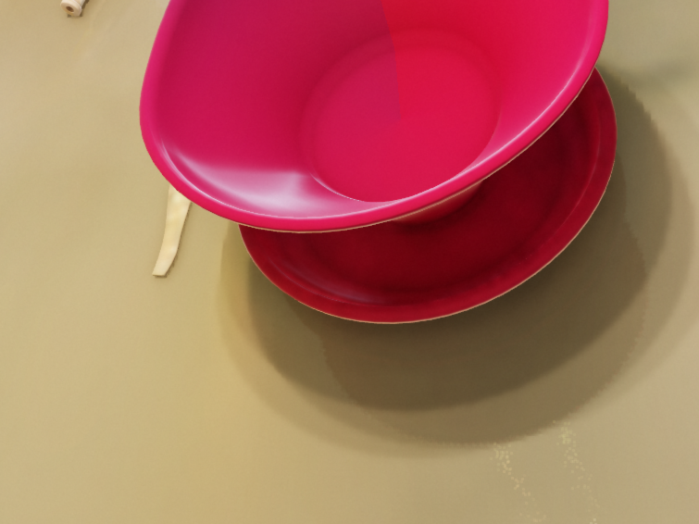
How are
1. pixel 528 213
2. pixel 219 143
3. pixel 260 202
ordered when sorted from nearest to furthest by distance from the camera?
pixel 260 202 → pixel 219 143 → pixel 528 213

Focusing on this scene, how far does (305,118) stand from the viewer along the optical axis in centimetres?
61.7

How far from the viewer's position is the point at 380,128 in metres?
0.600

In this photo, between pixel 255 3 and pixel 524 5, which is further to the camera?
pixel 255 3

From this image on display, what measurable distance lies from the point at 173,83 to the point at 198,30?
0.046m

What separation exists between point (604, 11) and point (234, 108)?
23.4 cm

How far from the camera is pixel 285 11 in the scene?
2.015ft

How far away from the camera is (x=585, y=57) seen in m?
0.456

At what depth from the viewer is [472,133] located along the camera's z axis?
57.5 centimetres

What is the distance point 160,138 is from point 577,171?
0.262 metres

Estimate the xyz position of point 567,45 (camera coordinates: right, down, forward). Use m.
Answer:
(0.117, -0.116, 0.501)

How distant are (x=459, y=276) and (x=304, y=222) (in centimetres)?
16.6

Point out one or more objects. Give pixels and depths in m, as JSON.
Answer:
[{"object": "thread spool", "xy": [75, 5], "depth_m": 0.858}, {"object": "magenta round container", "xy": [365, 81], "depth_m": 0.625}, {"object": "long fabric offcut", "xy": [175, 218], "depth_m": 0.699}]

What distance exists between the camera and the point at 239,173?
55.0 cm

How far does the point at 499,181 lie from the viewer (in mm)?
619

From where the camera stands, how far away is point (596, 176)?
559 millimetres

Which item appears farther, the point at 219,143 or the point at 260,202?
the point at 219,143

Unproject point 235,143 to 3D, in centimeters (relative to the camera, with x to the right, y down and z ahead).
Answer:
(-7.0, -7.2, 57.0)
